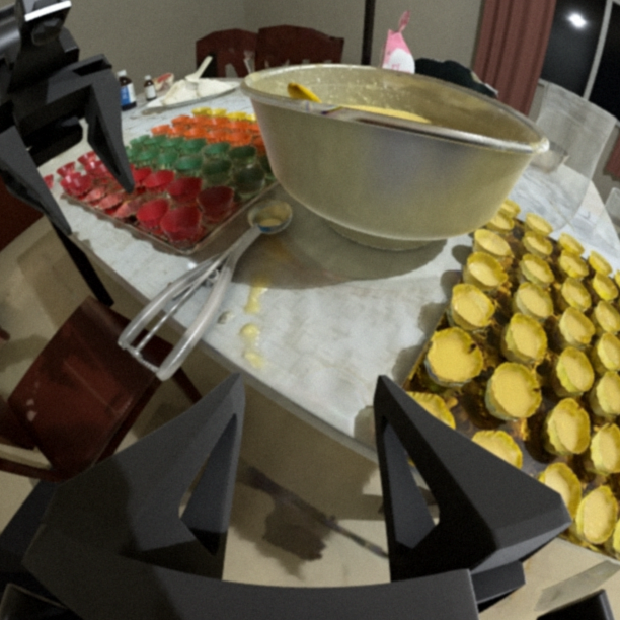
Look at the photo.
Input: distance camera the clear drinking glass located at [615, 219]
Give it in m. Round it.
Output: 0.29 m
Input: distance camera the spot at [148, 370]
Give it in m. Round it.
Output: 0.63 m
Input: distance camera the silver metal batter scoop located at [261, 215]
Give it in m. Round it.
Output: 0.31 m
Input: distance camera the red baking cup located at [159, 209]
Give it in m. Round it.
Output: 0.31 m
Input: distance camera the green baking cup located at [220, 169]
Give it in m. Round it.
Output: 0.36 m
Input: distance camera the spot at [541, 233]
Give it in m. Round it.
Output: 0.30 m
